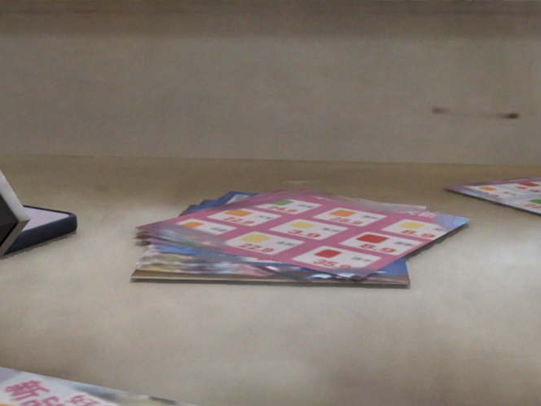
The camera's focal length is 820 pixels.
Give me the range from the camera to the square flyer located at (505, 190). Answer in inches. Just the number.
22.6
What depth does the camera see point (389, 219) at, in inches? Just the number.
19.3
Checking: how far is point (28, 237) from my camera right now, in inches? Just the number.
17.3
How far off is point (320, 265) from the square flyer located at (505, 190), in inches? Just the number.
8.8
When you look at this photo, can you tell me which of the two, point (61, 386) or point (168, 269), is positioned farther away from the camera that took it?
point (168, 269)
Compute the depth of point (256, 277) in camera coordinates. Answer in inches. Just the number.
15.4
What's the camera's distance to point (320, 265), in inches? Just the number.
15.9
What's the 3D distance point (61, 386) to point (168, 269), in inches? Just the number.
5.1
